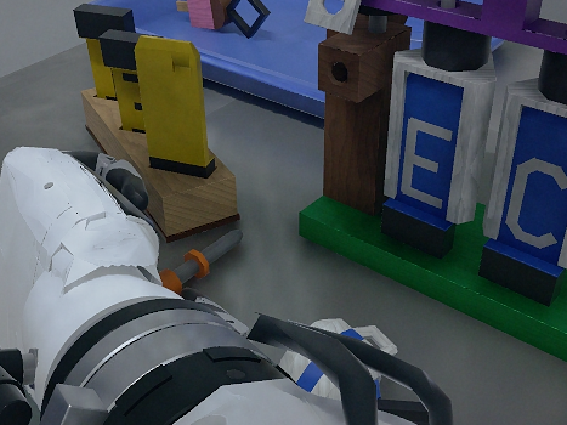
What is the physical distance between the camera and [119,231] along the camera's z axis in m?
0.239

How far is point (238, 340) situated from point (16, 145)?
1.238 ft

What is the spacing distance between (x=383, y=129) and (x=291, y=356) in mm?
137

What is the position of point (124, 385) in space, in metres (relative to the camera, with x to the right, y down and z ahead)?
(-0.035, 0.038, 0.163)

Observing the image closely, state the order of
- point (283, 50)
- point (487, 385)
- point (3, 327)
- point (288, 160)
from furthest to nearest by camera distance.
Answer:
point (283, 50)
point (288, 160)
point (487, 385)
point (3, 327)

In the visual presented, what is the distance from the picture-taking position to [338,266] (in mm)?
393

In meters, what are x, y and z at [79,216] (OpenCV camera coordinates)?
(-0.065, 0.001, 0.232)

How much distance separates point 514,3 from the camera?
286 mm

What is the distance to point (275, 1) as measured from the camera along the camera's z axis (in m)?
0.734

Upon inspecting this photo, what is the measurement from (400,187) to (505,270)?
6.6 cm

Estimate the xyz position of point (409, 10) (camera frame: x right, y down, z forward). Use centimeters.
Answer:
(5.4, -8.7, 31.7)

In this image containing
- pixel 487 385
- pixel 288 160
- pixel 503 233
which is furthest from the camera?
pixel 288 160

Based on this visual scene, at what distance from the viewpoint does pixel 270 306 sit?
1.207ft

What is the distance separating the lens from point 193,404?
15.2cm

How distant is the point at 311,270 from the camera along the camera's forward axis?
1.282 ft

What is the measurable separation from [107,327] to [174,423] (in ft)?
0.137

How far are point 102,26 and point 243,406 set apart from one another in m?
0.362

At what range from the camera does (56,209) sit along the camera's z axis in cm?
24.0

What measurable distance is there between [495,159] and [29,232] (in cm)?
20.0

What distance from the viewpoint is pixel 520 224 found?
336mm

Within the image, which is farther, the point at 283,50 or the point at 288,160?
the point at 283,50

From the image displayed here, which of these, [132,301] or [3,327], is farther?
[3,327]

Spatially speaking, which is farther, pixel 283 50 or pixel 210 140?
pixel 283 50
